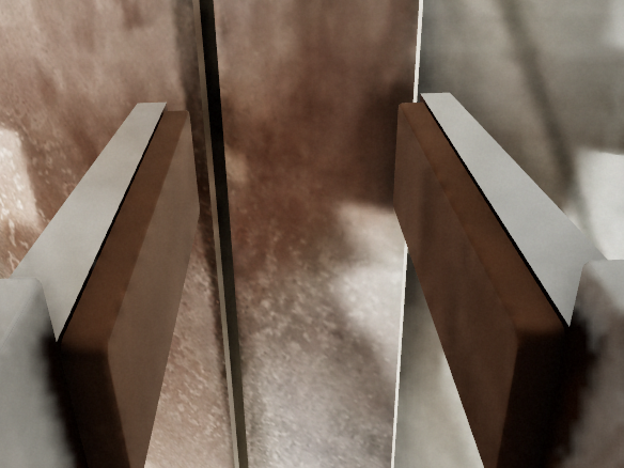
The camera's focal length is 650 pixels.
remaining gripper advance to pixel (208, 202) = 1.6in
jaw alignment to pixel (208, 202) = 0.7in to the left, 1.1in down
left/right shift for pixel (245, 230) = 0.4in to the left
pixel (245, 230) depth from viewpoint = 5.2in
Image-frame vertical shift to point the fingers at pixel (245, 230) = Down
